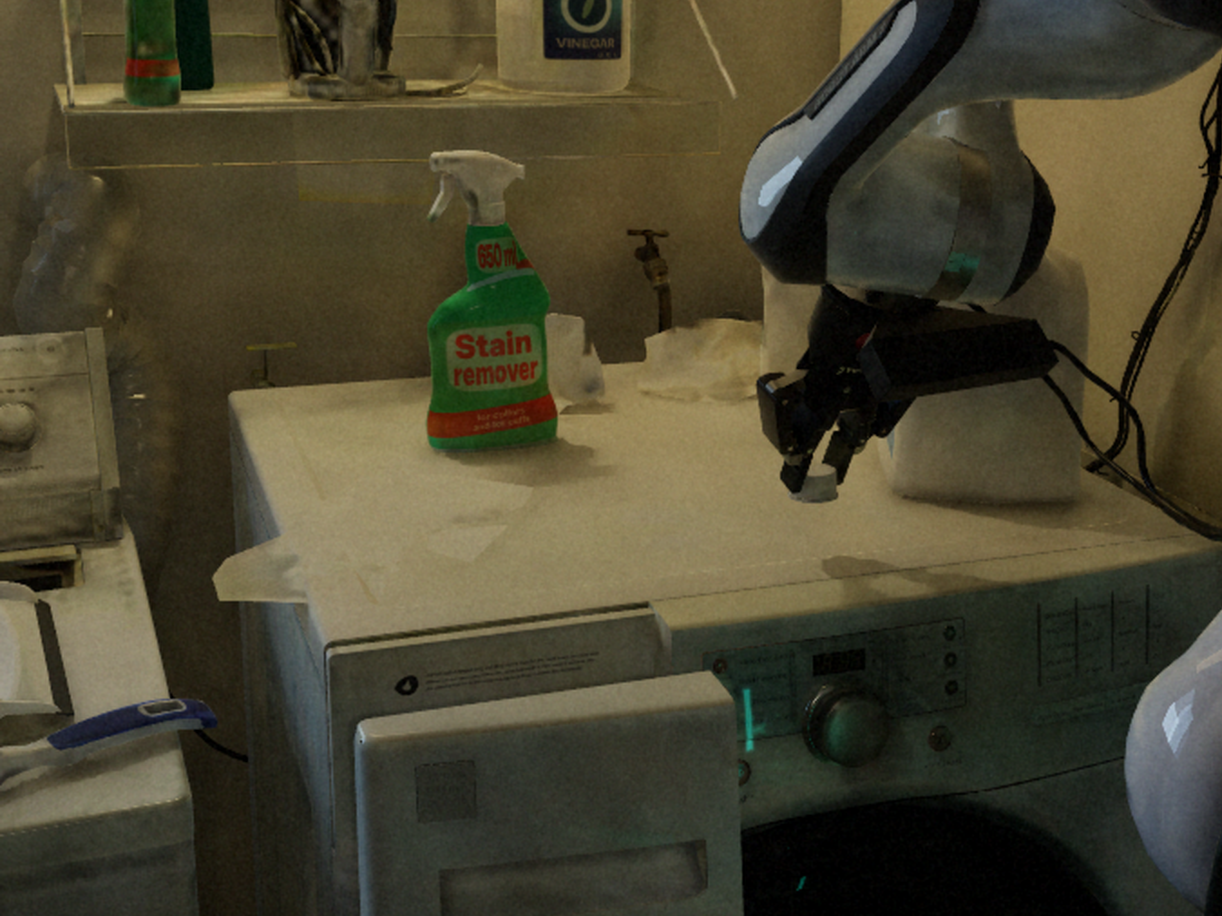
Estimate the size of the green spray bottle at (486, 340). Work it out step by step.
True size ≈ 19.8 cm
Opposite edges: (479, 226), (493, 450)
Size in the image = sqrt((493 - 479)^2 + (450 - 226)^2) = 224 px
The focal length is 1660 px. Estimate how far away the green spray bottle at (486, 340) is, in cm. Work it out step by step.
Depth = focal length * true size / size in the image = 1660 * 19.8 / 224 = 146.7 cm
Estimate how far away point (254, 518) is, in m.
1.46
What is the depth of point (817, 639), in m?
1.14
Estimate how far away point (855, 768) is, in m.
1.15
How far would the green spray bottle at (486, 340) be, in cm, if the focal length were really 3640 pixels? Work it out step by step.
Depth = focal length * true size / size in the image = 3640 * 19.8 / 224 = 321.8 cm
